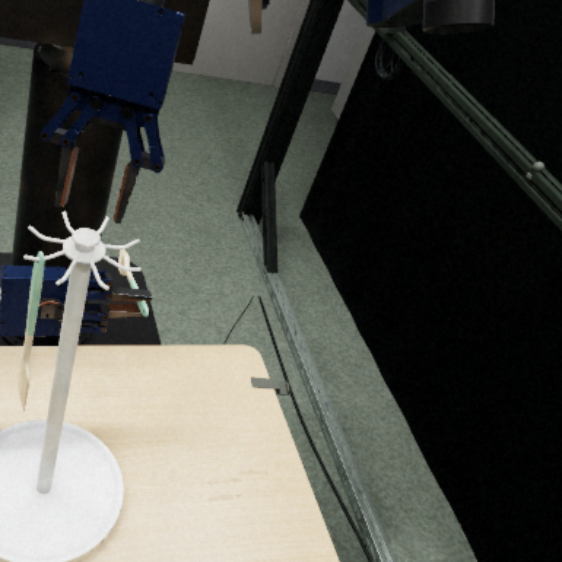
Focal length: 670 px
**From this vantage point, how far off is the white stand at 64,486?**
878 mm.

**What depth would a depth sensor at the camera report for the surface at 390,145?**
2175 mm.

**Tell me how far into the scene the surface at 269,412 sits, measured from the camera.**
1107 mm.

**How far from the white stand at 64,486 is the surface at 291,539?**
317 mm.

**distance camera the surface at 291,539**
951 mm.

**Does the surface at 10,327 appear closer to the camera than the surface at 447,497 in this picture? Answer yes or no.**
Yes.

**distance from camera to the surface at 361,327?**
2288 mm.

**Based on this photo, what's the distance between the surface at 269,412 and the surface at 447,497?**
974 mm.

